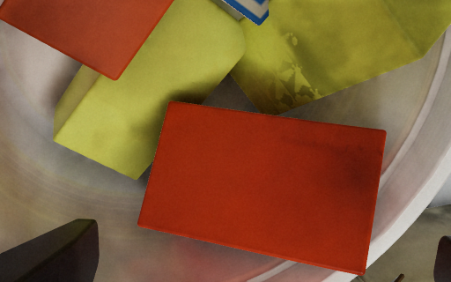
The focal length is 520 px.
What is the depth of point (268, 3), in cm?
12.7
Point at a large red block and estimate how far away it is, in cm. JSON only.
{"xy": [282, 181], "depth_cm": 13.0}
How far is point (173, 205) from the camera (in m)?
0.135
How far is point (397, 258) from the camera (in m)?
0.214
